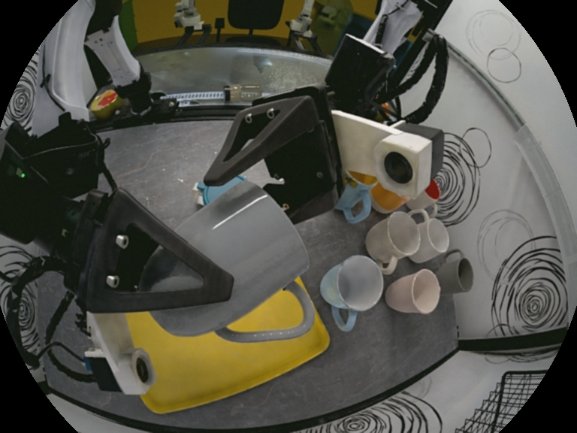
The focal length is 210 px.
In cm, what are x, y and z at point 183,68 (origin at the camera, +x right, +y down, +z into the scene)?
(-38.3, -53.9, 55.7)

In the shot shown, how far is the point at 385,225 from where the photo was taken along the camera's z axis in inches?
14.33

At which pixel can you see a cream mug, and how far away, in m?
(406, 242), 0.401 m

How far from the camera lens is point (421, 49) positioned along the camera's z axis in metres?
0.505

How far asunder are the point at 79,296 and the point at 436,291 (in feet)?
1.609

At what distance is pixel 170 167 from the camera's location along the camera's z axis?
1.341ft

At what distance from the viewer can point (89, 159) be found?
0.428 feet

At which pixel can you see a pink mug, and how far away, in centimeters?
[419, 285], 36.6 centimeters

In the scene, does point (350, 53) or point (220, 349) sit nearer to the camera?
point (350, 53)

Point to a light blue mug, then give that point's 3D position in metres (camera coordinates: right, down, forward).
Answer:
[343,289], at (0.108, 0.142, 0.380)

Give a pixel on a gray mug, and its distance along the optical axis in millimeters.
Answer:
[246,222], 111 millimeters

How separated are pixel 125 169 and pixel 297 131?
0.476m

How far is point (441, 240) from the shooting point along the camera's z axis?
1.359 ft

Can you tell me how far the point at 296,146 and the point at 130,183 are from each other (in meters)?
0.421

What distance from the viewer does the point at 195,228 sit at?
110 millimetres

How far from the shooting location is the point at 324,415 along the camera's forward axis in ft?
0.943

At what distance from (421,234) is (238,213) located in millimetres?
435

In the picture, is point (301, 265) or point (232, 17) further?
point (232, 17)

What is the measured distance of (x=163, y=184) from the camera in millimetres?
390

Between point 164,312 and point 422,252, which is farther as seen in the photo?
point 422,252

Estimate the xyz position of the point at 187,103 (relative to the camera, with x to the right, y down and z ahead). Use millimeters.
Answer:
(-290, -324, 487)
